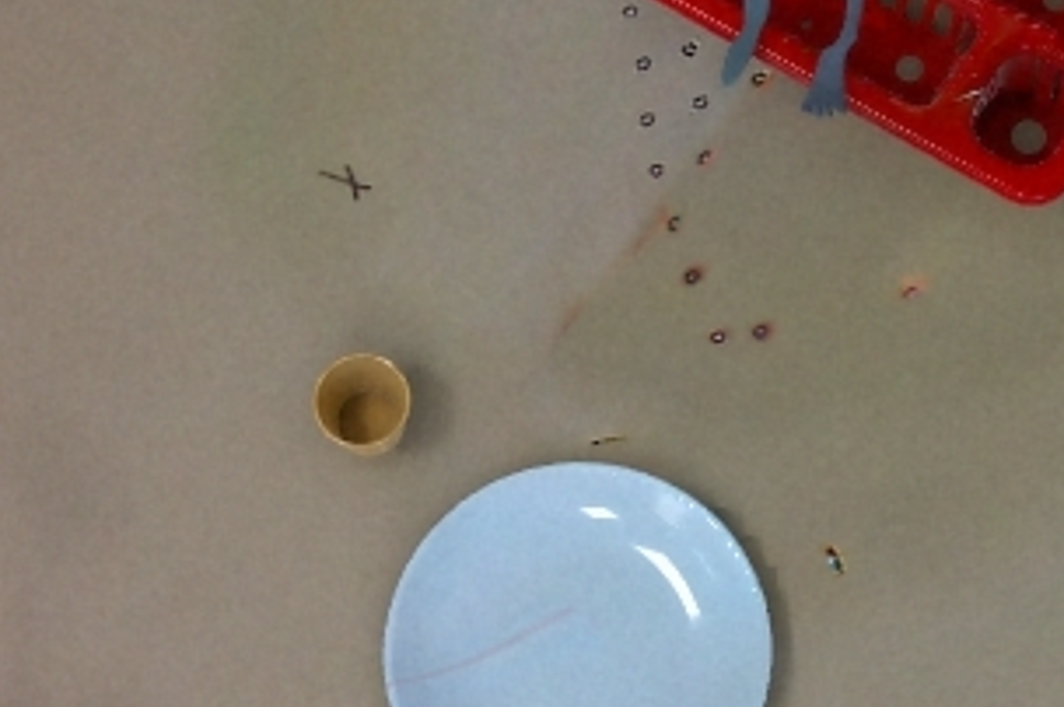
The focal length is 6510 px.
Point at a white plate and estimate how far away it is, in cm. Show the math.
Pixel: (600, 579)
Endpoints: (385, 654), (772, 654)
Size in the image = 772 - 385 = 387 px
Actual size ~ 19.6 cm
Distance = focal length * actual size / size in the image = 6510 * 19.6 / 387 = 329.7 cm
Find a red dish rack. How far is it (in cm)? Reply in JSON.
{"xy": [960, 138], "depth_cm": 332.5}
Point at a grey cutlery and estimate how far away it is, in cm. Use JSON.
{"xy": [817, 99], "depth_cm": 332.4}
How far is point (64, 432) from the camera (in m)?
3.355
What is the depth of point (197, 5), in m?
3.413
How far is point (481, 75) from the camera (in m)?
3.404
